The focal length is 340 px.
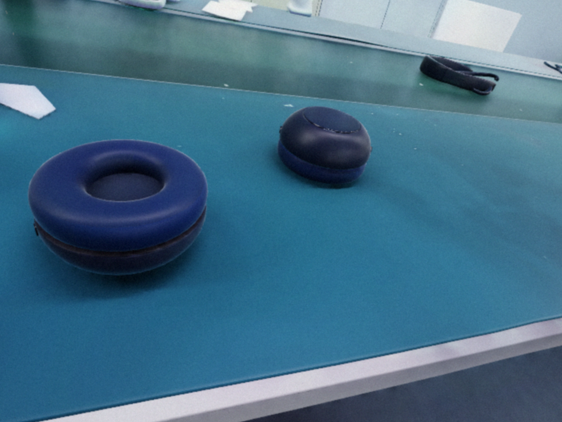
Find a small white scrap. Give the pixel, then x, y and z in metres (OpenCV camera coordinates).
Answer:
(17,95), at (-0.227, -0.100, 0.301)

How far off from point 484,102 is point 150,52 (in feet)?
1.959

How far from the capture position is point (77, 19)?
54.5 centimetres

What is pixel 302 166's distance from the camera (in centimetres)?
27.4

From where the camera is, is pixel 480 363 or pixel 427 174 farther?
pixel 427 174

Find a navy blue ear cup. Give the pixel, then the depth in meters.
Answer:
(125, 223), 0.147 meters

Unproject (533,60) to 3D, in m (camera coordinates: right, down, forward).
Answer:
(1.008, -0.599, 1.319)

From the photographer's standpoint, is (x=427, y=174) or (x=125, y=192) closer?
(x=125, y=192)

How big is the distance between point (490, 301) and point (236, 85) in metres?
0.374

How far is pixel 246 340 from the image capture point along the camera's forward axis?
163 millimetres

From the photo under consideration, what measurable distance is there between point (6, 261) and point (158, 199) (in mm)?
84

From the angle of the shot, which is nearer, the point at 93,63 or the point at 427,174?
the point at 427,174

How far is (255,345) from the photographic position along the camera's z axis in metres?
0.162

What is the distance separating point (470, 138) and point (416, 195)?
0.211 m

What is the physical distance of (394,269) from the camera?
22.0 cm

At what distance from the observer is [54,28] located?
490 mm

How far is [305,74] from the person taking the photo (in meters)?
0.553

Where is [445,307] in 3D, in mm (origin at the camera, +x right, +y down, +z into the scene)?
(97, 57, 202)

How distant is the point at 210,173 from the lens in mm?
266
